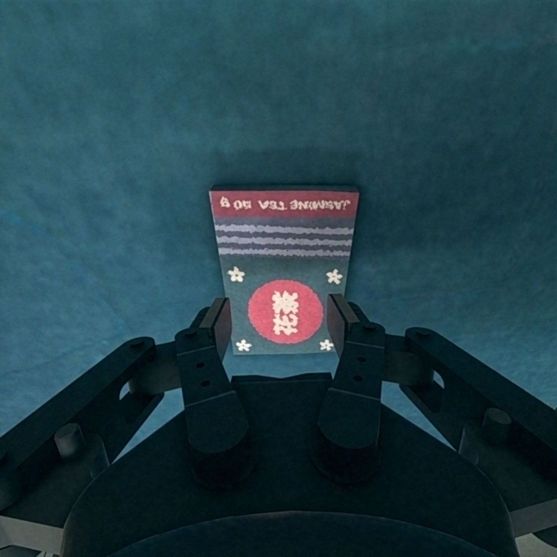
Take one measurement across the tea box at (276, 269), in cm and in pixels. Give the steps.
True size ≈ 9.4 cm
Endpoints: (221, 269), (347, 270)
Size in pixels = √((347 - 221)² + (270 - 269)²) = 126 px
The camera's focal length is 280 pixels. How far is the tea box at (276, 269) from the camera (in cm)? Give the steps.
Depth = focal length · true size / size in pixels = 280 · 9.4 / 126 = 20.9 cm
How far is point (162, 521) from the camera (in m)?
0.049
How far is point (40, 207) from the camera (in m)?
0.196
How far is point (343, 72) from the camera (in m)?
0.160
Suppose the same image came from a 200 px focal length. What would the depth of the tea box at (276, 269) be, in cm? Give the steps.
Depth = focal length · true size / size in pixels = 200 · 9.4 / 126 = 14.9 cm
